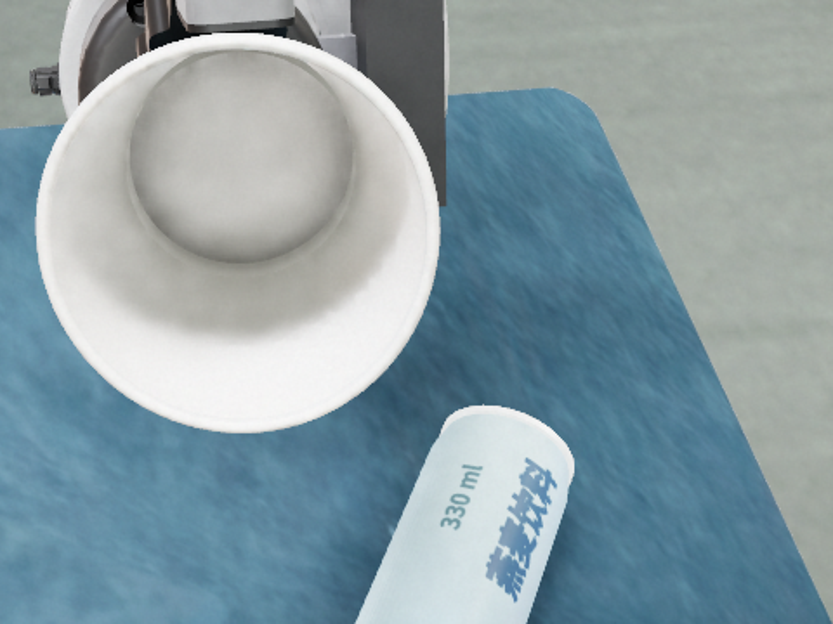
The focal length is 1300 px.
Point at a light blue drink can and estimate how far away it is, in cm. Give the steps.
Position in the image: (488, 455)
Edge pixels: (407, 504), (546, 564)
Size in pixels = sqrt((546 - 407)^2 + (564 - 504)^2) = 151 px
Real size ≈ 5.4 cm
Distance = focal length * real size / size in pixels = 1300 * 5.4 / 151 = 46.5 cm
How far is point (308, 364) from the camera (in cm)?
25.6
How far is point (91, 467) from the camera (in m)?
0.538
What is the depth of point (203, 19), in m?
0.257
